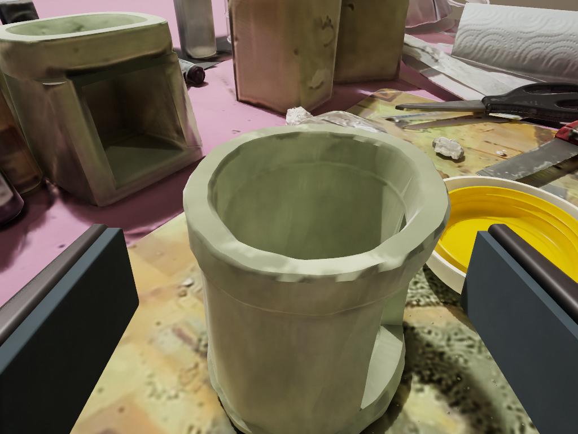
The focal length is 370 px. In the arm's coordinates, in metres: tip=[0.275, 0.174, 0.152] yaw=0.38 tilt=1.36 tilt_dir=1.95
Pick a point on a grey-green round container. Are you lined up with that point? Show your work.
Grey-green round container: at (341, 203)
Where the gripper would land if lowered straight down: (295, 389)
Error right in the picture ≈ 0.017 m
Error up in the picture ≈ 0.049 m
Picture right, in the arm's axes = (cos(yaw), sin(yaw)) = (cos(0.38), sin(0.38)) = (0.929, 0.371)
Picture up, in the arm's axes = (-sin(yaw), cos(yaw)) = (-0.371, 0.929)
Move = error right · picture right + error up · picture up = 0.017 · (0.929, 0.371) + 0.049 · (-0.371, 0.929) = (-0.002, 0.052) m
New position = tip + move = (0.275, 0.174) + (-0.002, 0.052) = (0.273, 0.226) m
Length of the move = √((-0.002)² + 0.052²) = 0.052 m
Lined up (within 0.02 m)? 0.052 ≥ 0.02, so no
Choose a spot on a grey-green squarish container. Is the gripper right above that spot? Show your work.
Grey-green squarish container: at (128, 109)
Where the gripper would land if lowered straight down: (295, 389)
Error right in the picture ≈ -0.118 m
Error up in the picture ≈ 0.198 m
Picture right, in the arm's axes = (cos(yaw), sin(yaw)) = (cos(0.38), sin(0.38)) = (0.929, 0.371)
Picture up, in the arm's axes = (-sin(yaw), cos(yaw)) = (-0.371, 0.929)
Move = error right · picture right + error up · picture up = -0.118 · (0.929, 0.371) + 0.198 · (-0.371, 0.929) = (-0.183, 0.140) m
New position = tip + move = (0.275, 0.174) + (-0.183, 0.140) = (0.092, 0.314) m
Length of the move = √((-0.183)² + 0.140²) = 0.230 m
Lined up (within 0.02 m)? 0.230 ≥ 0.02, so no
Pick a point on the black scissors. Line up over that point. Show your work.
Black scissors: at (561, 105)
Where the gripper would land if lowered straight down: (295, 389)
Error right in the picture ≈ 0.224 m
Error up in the picture ≈ 0.241 m
Picture right, in the arm's axes = (cos(yaw), sin(yaw)) = (cos(0.38), sin(0.38)) = (0.929, 0.371)
Picture up, in the arm's axes = (-sin(yaw), cos(yaw)) = (-0.371, 0.929)
Move = error right · picture right + error up · picture up = 0.224 · (0.929, 0.371) + 0.241 · (-0.371, 0.929) = (0.119, 0.307) m
New position = tip + move = (0.275, 0.174) + (0.119, 0.307) = (0.394, 0.481) m
Length of the move = √(0.119² + 0.307²) = 0.329 m
Lined up to begin with (within 0.02 m)? 0.329 ≥ 0.02, so no
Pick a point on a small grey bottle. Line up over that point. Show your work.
Small grey bottle: at (190, 12)
Where the gripper would land if lowered straight down: (295, 389)
Error right in the picture ≈ -0.112 m
Error up in the picture ≈ 0.400 m
Picture right, in the arm's axes = (cos(yaw), sin(yaw)) = (cos(0.38), sin(0.38)) = (0.929, 0.371)
Picture up, in the arm's axes = (-sin(yaw), cos(yaw)) = (-0.371, 0.929)
Move = error right · picture right + error up · picture up = -0.112 · (0.929, 0.371) + 0.400 · (-0.371, 0.929) = (-0.252, 0.330) m
New position = tip + move = (0.275, 0.174) + (-0.252, 0.330) = (0.023, 0.504) m
Length of the move = √((-0.252)² + 0.330²) = 0.415 m
Lined up to begin with (within 0.02 m)? 0.415 ≥ 0.02, so no
